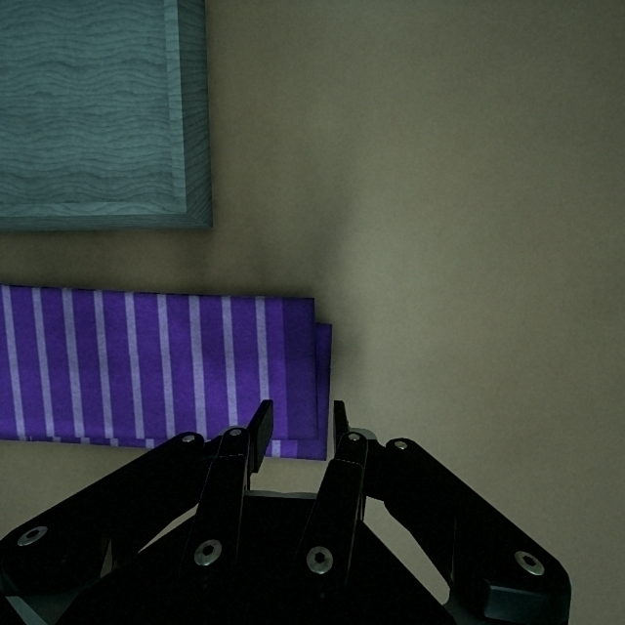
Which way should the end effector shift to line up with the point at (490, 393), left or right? Right, judging by the image.
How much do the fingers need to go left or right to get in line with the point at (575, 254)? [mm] I'd say 198 millimeters right.
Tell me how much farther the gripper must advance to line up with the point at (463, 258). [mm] It's 51 millimeters.
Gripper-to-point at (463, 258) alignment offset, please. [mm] 117 millimeters right and 101 millimeters up.
